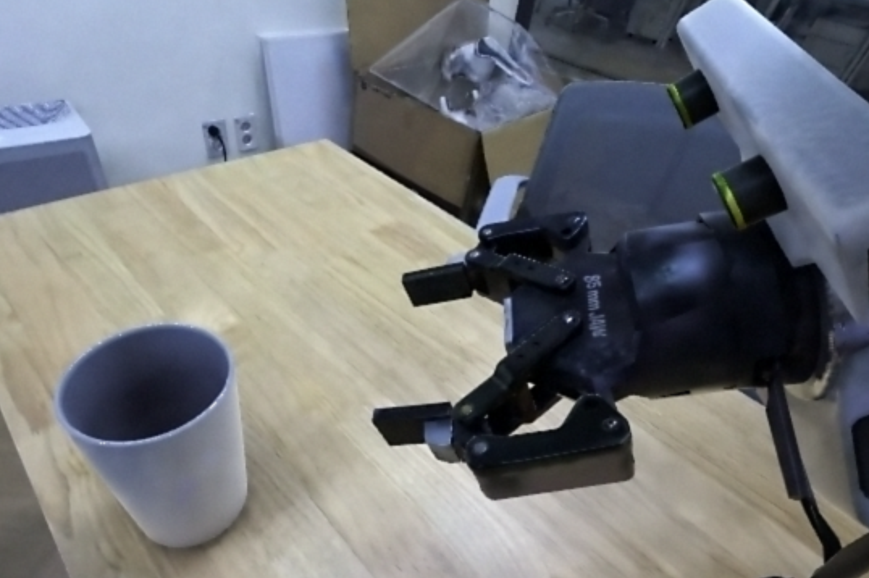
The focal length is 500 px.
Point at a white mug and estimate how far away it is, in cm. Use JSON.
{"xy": [191, 480], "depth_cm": 26.9}
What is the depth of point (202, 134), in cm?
163.1
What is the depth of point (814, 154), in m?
0.111
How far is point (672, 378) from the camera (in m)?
0.190
